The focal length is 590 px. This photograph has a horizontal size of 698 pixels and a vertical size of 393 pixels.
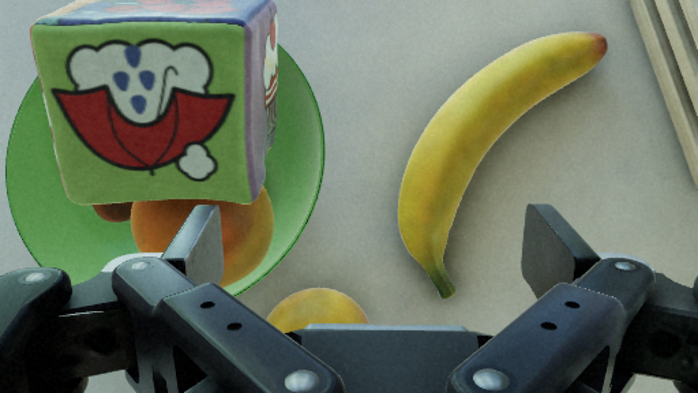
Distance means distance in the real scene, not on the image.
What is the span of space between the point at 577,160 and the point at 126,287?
30.8 cm

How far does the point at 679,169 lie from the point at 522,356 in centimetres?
32.5

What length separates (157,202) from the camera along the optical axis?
27.6cm

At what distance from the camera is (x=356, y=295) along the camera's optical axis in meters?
0.349

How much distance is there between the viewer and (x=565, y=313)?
3.81 inches

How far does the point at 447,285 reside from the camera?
0.327 meters

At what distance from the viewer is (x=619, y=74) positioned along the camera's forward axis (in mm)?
369

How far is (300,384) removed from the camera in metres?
0.079

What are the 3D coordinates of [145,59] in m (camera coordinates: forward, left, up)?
(0.209, 0.072, 0.048)

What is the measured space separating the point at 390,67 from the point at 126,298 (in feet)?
0.946

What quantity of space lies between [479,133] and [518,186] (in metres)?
0.055

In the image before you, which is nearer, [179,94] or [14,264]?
[179,94]

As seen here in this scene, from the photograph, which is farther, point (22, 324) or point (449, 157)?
point (449, 157)

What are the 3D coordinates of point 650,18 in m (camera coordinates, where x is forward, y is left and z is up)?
(0.360, -0.184, 0.108)

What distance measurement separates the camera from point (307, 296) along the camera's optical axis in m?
0.304

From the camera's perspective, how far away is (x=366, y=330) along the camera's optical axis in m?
0.105

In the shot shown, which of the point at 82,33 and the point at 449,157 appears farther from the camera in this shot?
the point at 449,157

